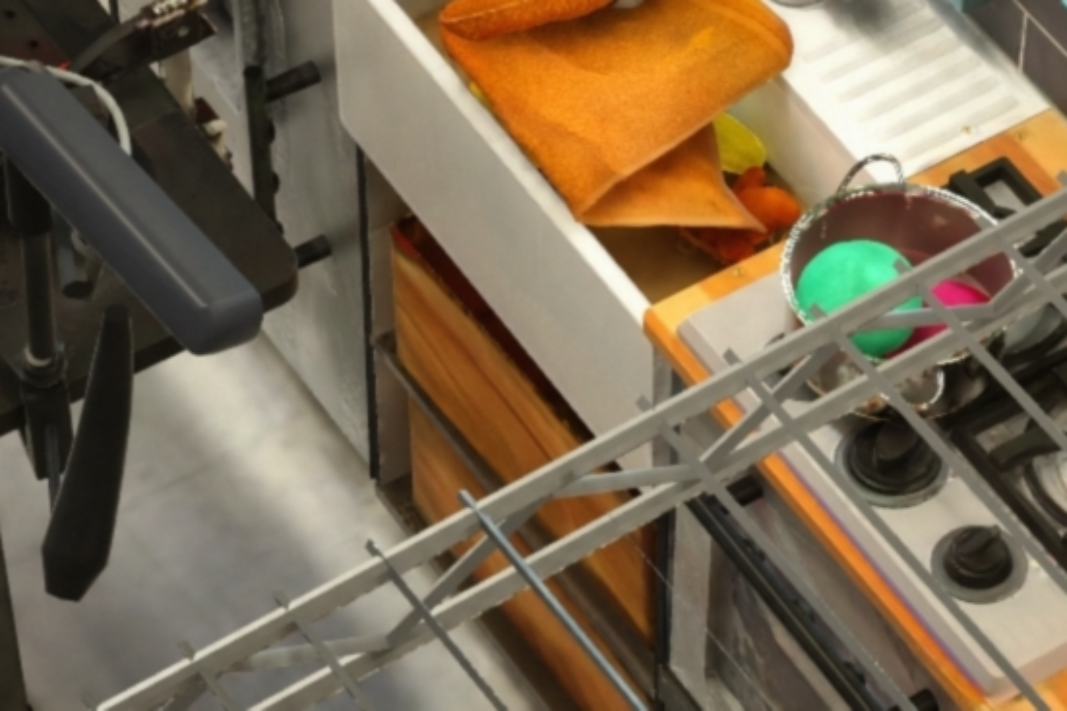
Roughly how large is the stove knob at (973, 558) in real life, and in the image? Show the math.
Physical size: about 3.6 cm
Opposite edges: (943, 561), (1012, 555)
Apparent size = sqrt((1012 - 943)^2 + (561 - 555)^2) = 69 px
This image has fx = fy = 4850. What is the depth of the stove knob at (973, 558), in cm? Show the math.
Depth = focal length * physical size / apparent size = 4850 * 3.6 / 69 = 253.0 cm
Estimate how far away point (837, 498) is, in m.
2.545
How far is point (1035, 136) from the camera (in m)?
2.734
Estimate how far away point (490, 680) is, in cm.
318.4
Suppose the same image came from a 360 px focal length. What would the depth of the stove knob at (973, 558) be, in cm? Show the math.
Depth = focal length * physical size / apparent size = 360 * 3.6 / 69 = 18.8 cm
